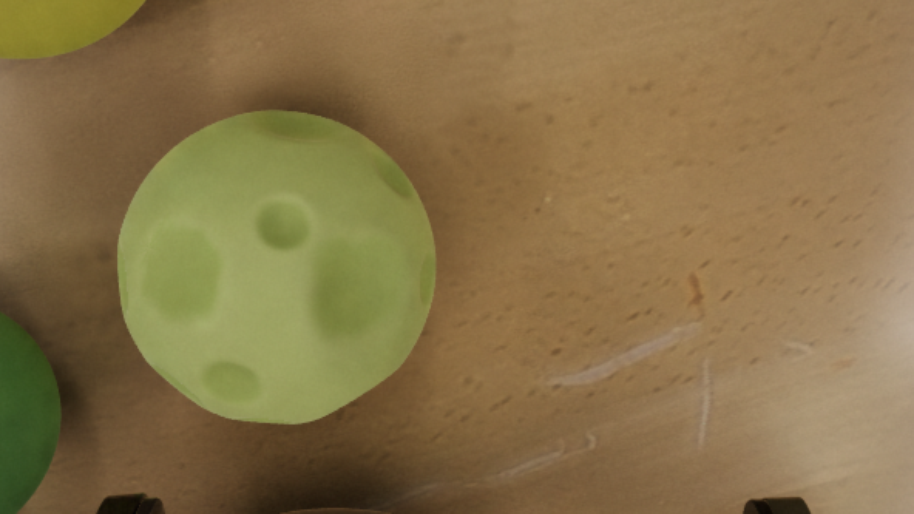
teleop check: sideways distance from claw to the light green ball near (329, 269) in cm? Round it. Reply in plain English.
Looks like 2 cm left.
Please say distance from gripper finger tip until point (355, 8). I need it in cm. Round it. Reply in plain English.
About 11 cm from point (355, 8).
Does the ray from the fingers go within 4 cm of point (343, 402)?
Yep.
How much more forward travel do the fingers need to be level with the light green ball near (329, 269) in cm? Round it. Reply in plain English.
The light green ball near (329, 269) is 3 cm ahead.
To get the tool pointing straight at point (524, 500), which way do I go and by how much in cm? Round it. Reply in plain English.
About 2 cm right and 7 cm down.
depth of point (524, 500)
I need it in cm. Round it. Reply in plain English.
Roughly 26 cm from the viewpoint.
how far away is point (343, 402) from the camera in this shot
I need it in cm. Round it. Reply in plain English.
It's 18 cm away.
